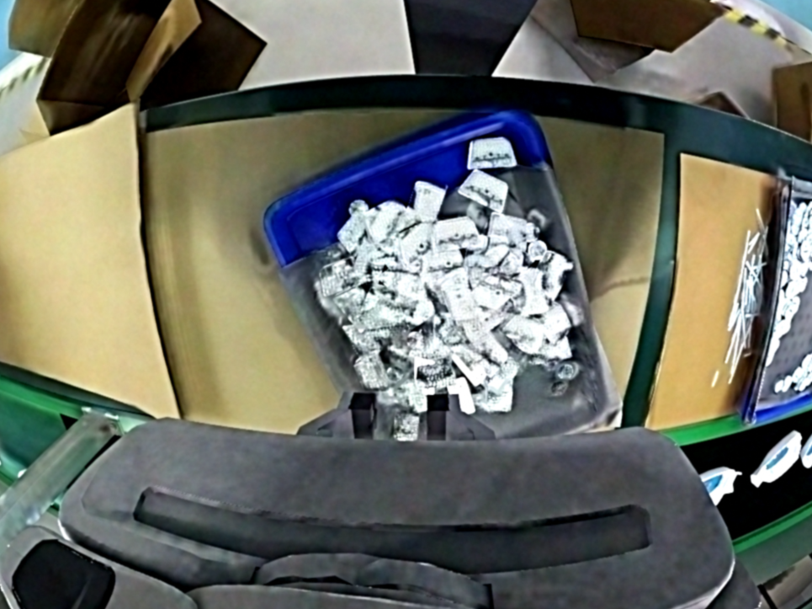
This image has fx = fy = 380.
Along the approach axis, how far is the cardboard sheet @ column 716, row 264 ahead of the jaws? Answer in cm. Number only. 18.2
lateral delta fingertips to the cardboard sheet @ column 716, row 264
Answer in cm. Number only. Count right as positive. +32.7
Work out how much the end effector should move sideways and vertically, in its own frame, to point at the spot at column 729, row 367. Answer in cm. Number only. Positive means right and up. +39.5, -9.6
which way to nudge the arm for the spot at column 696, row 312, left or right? right
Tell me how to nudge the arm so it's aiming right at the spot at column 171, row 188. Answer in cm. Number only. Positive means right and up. -25.1, +11.4
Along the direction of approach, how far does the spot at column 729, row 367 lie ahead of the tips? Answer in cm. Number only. 18.5
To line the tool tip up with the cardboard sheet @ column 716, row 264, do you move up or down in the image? up
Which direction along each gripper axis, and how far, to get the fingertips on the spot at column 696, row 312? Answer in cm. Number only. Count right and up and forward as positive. +30.9, -2.0, +18.3
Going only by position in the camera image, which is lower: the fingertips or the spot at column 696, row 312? the fingertips
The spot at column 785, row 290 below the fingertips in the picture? no
